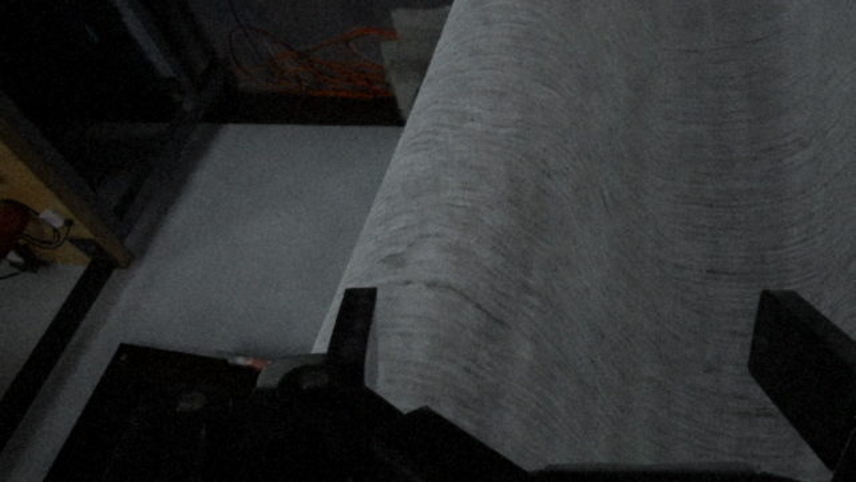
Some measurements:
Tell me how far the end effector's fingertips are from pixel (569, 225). ~5.2 centimetres.
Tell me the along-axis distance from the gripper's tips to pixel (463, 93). ~8.0 centimetres.
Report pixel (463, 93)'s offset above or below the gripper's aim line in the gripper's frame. Up by 3.9 centimetres.
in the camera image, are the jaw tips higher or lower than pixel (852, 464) Higher.
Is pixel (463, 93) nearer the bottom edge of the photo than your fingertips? No.
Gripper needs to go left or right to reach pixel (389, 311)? Left.
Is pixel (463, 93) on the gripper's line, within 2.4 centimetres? No.
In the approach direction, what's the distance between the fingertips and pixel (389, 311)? ~1.3 centimetres.
